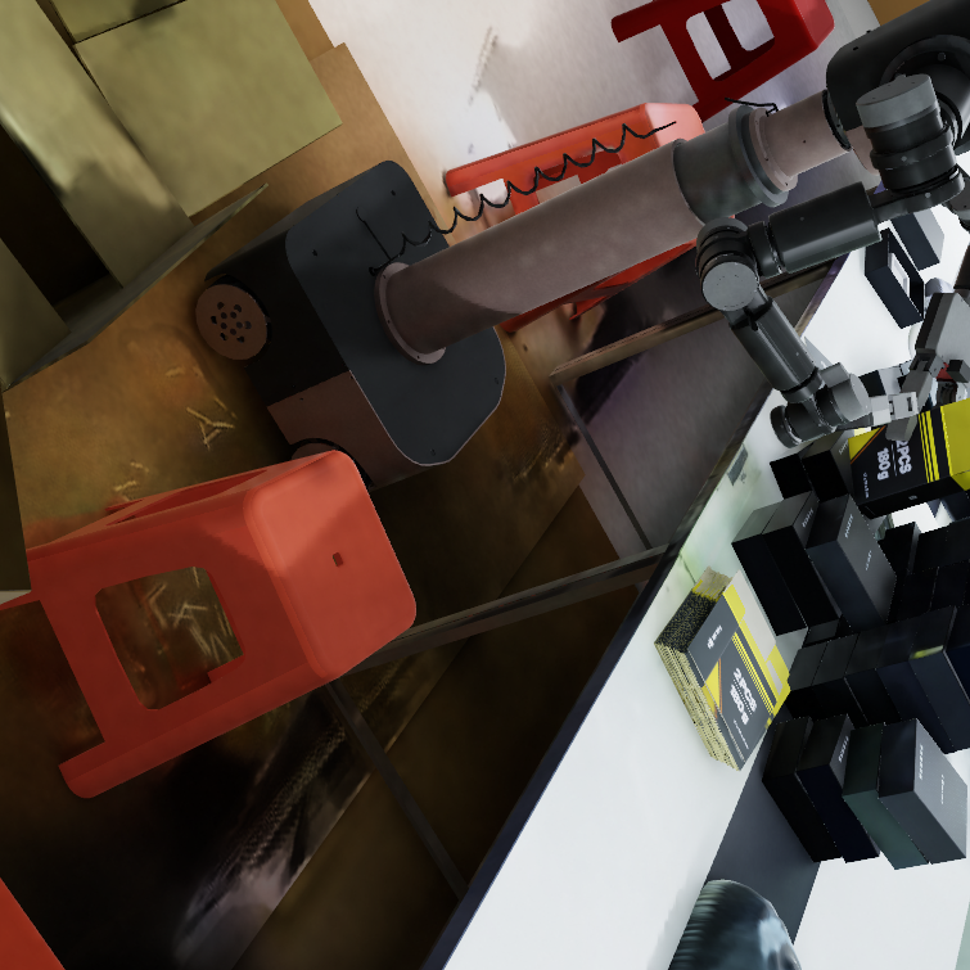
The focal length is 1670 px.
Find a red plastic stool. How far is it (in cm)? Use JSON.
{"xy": [247, 538], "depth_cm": 215.1}
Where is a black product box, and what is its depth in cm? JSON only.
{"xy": [920, 793], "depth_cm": 231.9}
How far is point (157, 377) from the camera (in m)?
2.786
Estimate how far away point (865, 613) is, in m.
2.551
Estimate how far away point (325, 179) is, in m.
3.357
